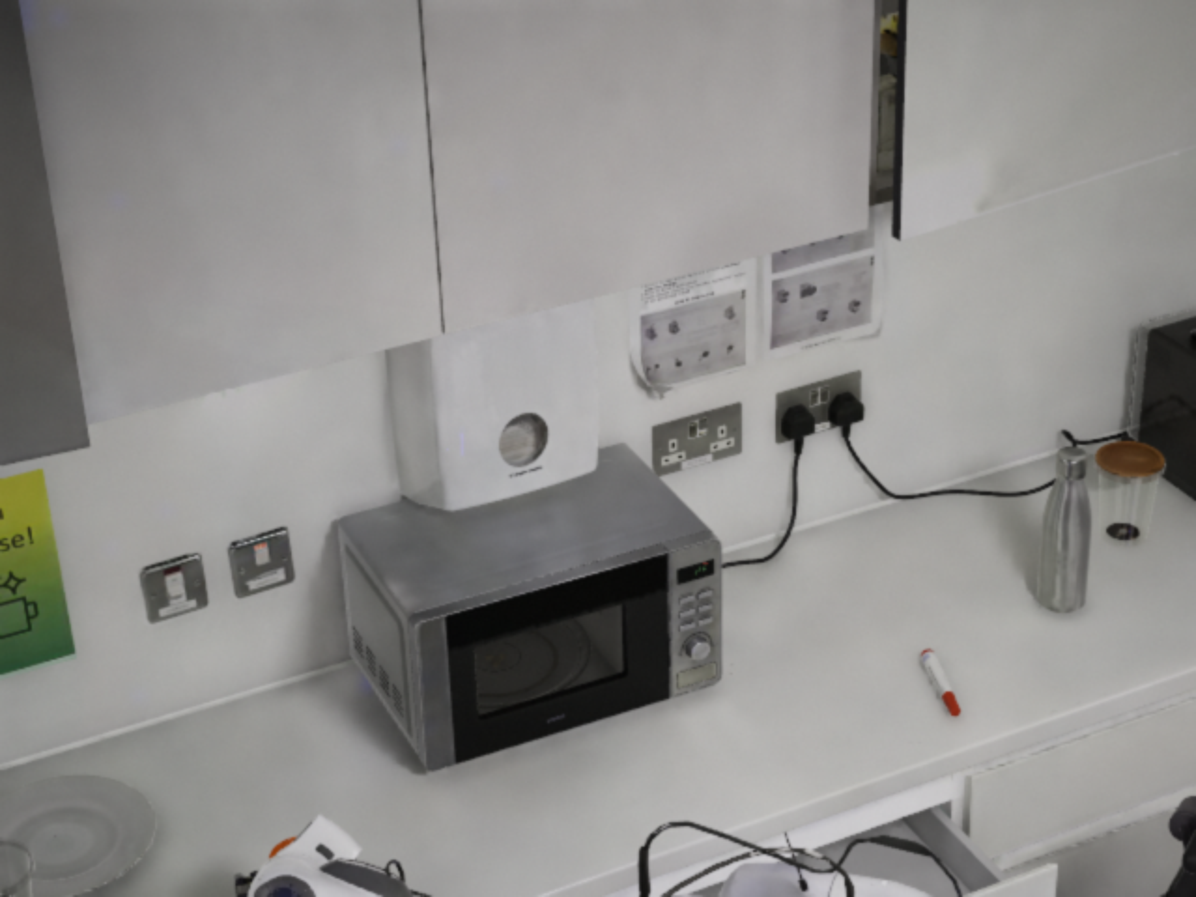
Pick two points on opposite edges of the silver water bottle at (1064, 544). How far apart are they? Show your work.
Real size ≈ 7.0 cm
Edges: (1041, 543), (1091, 547)
Size in pixels = √((1091 − 1041)² + (547 − 543)²) = 50 px
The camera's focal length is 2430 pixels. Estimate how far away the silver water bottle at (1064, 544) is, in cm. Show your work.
Depth = focal length × real size ÷ size in pixels = 2430 × 7.0 ÷ 50 = 340.2 cm
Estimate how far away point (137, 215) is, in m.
2.672
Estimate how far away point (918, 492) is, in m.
3.788
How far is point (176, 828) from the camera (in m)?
3.137
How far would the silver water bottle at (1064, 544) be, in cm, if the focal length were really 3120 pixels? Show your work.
Depth = focal length × real size ÷ size in pixels = 3120 × 7.0 ÷ 50 = 436.8 cm
